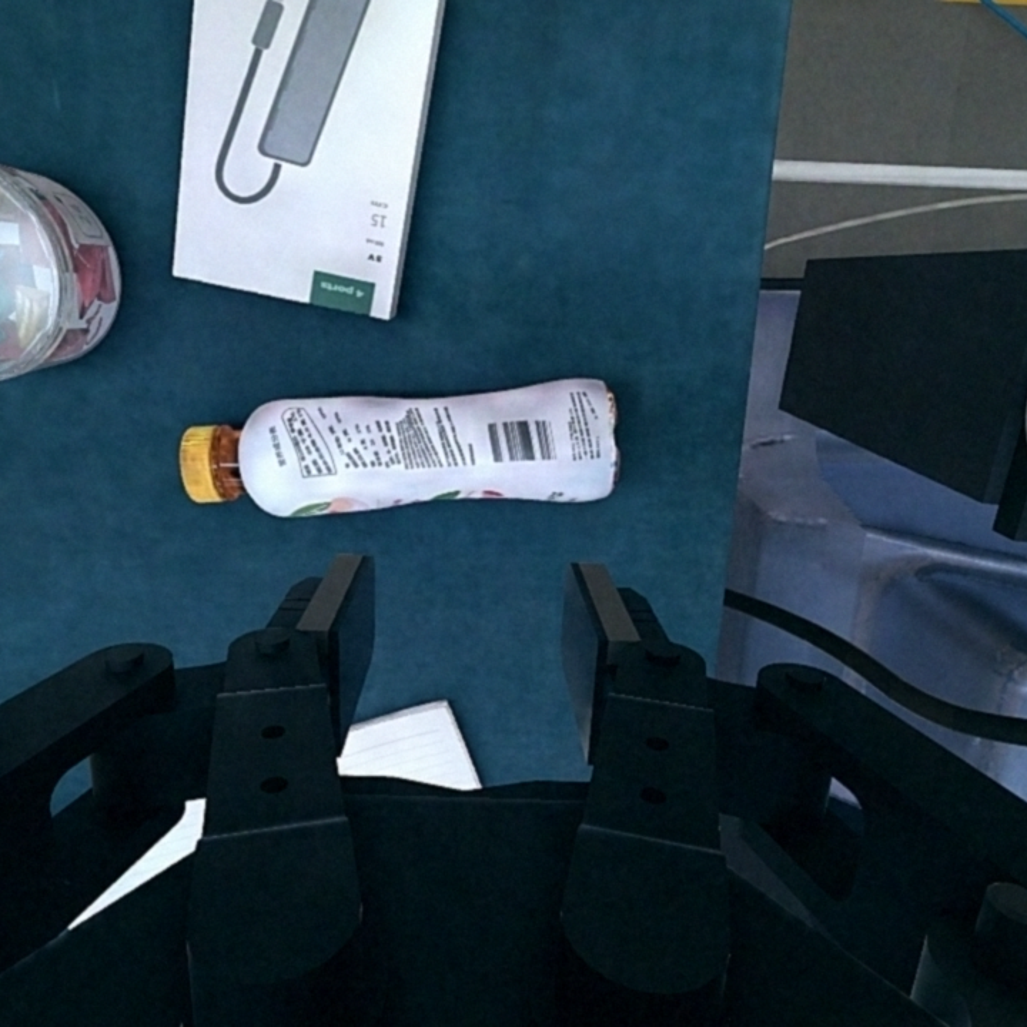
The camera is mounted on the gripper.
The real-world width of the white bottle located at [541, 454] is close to 5.3cm.
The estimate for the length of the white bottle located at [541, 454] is 20.0cm.
